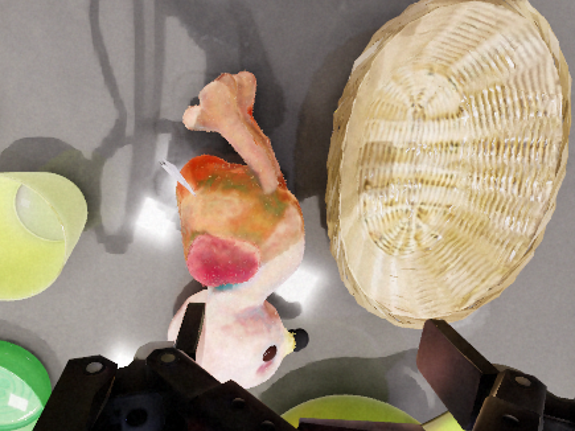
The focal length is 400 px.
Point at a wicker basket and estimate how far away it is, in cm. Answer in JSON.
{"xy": [414, 210], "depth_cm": 33.1}
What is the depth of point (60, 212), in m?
0.237
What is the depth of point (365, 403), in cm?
33.1
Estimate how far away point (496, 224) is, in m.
0.309
